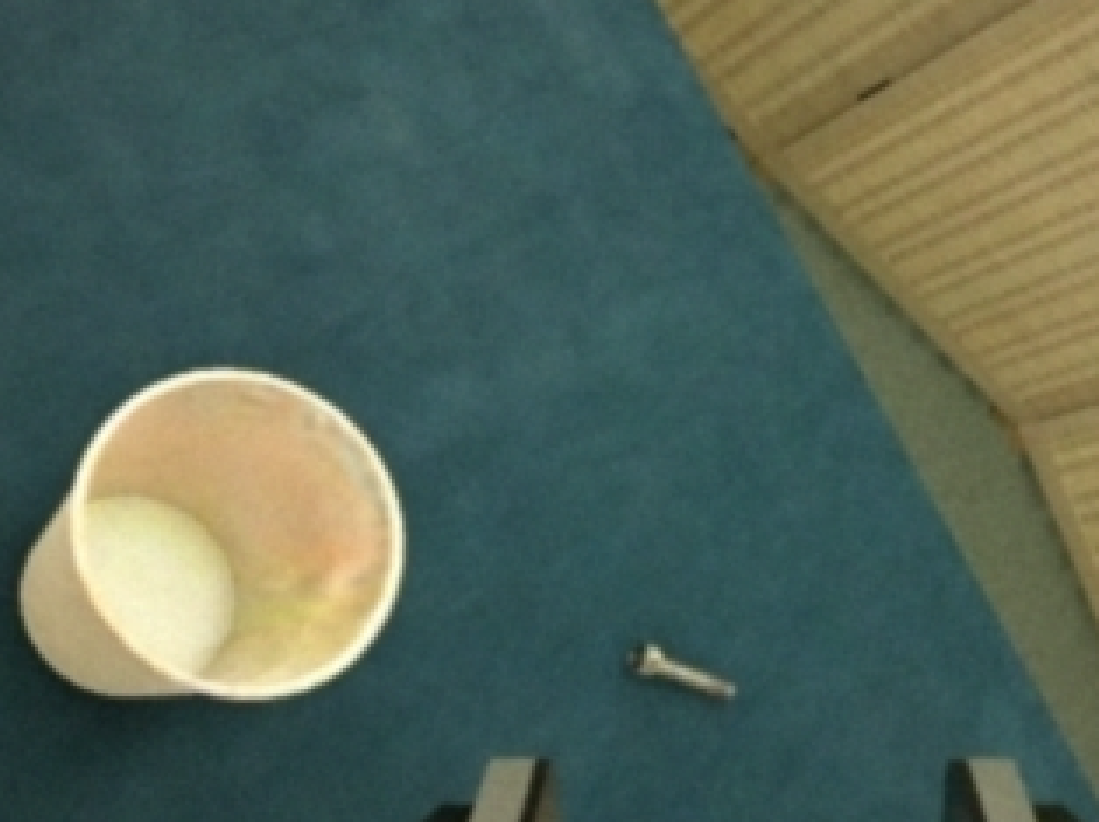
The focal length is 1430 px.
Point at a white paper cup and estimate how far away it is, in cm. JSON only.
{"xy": [295, 522], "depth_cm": 36.9}
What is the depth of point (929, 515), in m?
0.59
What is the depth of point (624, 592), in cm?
48.8
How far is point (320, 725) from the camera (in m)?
0.41
